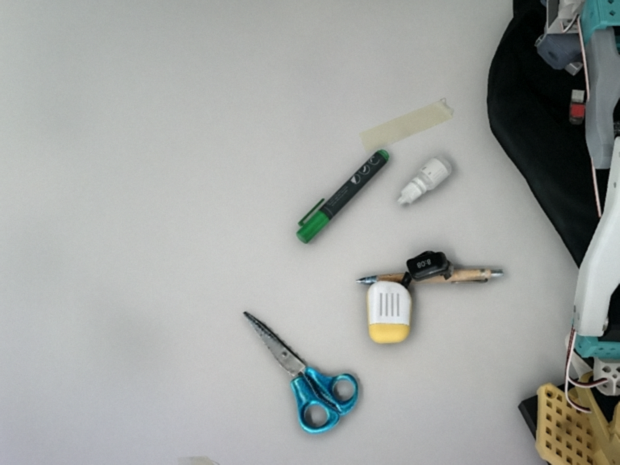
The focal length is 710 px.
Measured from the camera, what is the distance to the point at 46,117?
31.06 inches

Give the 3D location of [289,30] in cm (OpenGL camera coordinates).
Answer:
(-2.4, 23.5, -82.4)

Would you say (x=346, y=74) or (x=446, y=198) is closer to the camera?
(x=446, y=198)

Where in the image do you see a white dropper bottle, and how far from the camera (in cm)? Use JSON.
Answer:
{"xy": [434, 171], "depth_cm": 69.2}

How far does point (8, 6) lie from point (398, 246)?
576mm

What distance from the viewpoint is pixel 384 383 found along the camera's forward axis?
62.1cm

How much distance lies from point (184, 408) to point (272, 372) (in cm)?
8.3

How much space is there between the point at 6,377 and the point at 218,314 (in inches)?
7.86

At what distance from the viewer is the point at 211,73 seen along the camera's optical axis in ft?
2.630

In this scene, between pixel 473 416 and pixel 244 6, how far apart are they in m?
0.538

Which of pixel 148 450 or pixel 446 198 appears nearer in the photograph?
pixel 148 450

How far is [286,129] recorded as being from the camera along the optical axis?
0.758 meters

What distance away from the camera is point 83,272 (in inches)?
27.31

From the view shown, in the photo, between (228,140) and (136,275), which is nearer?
(136,275)

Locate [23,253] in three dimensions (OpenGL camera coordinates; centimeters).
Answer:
(-28.6, -2.1, -70.8)

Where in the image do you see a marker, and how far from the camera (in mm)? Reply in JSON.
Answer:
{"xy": [377, 165], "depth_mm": 711}

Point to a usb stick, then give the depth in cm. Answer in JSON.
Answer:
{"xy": [574, 117], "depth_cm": 71.0}

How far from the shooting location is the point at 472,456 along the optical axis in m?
0.587

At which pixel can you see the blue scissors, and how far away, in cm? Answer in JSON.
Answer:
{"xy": [327, 400], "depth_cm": 60.8}

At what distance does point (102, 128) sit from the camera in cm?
77.6

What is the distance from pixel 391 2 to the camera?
2.736 ft
